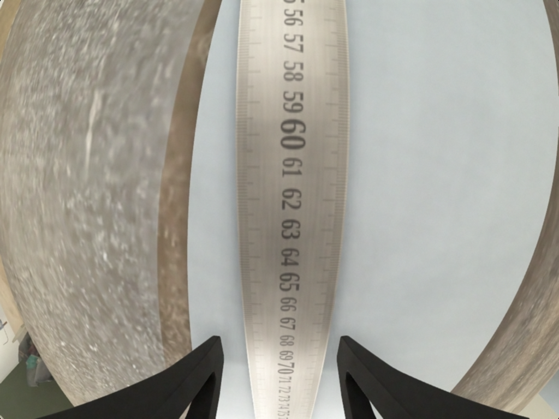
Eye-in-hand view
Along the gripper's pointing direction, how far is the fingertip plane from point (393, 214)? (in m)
Around 0.005 m to go.
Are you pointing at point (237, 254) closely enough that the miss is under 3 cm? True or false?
False
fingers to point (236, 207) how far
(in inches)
I'd put it at 2.3 in.
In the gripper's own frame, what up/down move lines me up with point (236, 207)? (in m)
It's 0.057 m up.
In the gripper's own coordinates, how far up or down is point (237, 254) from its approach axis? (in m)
It's 0.040 m up in the gripper's frame.
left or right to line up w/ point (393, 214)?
Right!
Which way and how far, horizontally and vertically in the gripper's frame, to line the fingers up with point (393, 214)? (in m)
You'd move 0.040 m right and 0.054 m up.
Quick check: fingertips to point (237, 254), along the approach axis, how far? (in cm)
0.6 cm along the approach axis.
